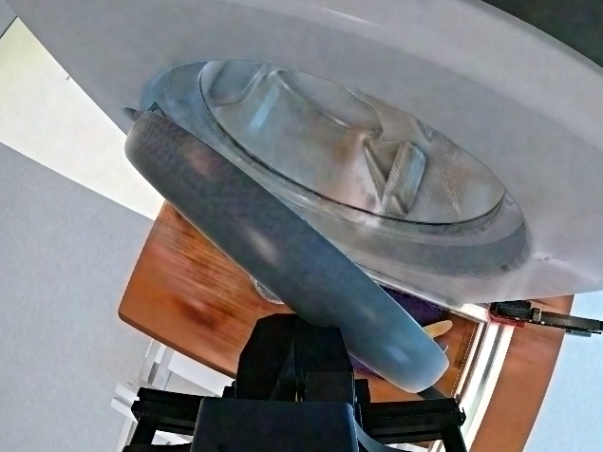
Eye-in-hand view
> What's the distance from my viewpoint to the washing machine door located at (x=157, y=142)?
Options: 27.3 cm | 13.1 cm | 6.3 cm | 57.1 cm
13.1 cm
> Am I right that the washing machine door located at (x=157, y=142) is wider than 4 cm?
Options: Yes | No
No
